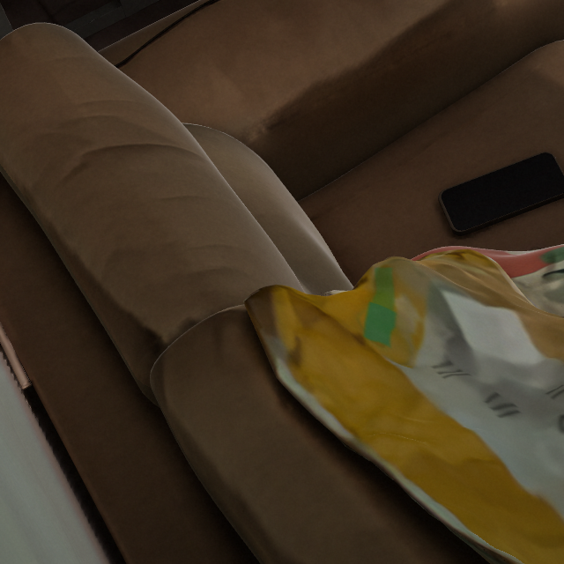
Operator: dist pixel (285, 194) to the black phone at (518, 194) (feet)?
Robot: 0.9 ft.
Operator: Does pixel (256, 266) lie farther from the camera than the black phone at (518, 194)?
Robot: No.
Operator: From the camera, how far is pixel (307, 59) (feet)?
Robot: 4.9 ft.
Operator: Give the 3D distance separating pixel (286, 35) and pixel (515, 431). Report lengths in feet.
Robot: 2.5 ft.
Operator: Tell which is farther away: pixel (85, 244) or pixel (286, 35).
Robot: Pixel (286, 35).
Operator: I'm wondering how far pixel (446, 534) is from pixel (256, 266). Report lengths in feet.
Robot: 1.0 ft.
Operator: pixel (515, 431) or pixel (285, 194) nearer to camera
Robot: Pixel (515, 431).
